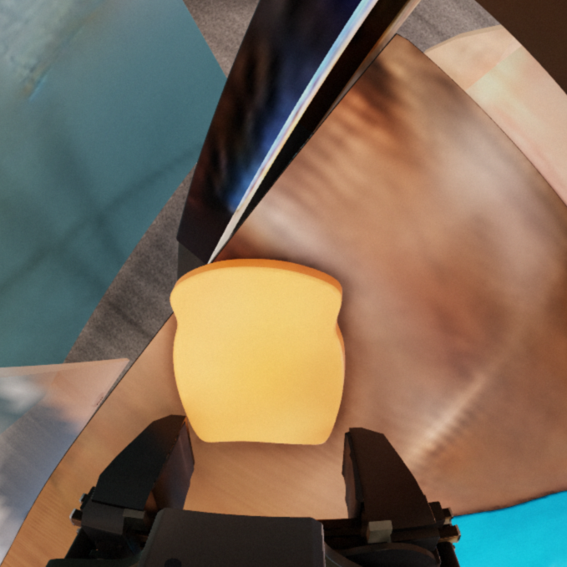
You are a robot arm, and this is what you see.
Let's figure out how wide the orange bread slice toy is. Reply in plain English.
The orange bread slice toy is approximately 54 millimetres in width.
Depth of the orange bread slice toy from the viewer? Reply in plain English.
Along the camera's viewing axis, the orange bread slice toy is 119 millimetres out.
